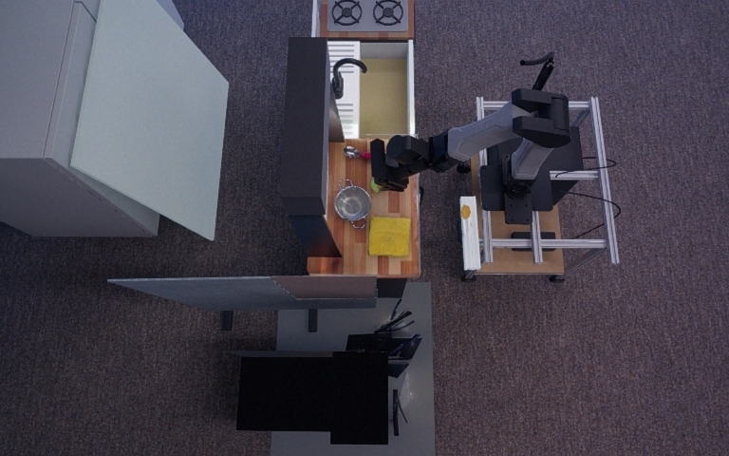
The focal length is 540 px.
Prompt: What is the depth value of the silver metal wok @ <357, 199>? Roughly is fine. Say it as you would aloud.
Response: One hundred forty-six centimetres

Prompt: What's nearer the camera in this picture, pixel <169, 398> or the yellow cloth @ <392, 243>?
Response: The yellow cloth @ <392, 243>

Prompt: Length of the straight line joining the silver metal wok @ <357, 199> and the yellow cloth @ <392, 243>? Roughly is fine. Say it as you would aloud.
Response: Sixteen centimetres

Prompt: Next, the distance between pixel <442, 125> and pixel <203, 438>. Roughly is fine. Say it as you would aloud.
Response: One hundred forty centimetres

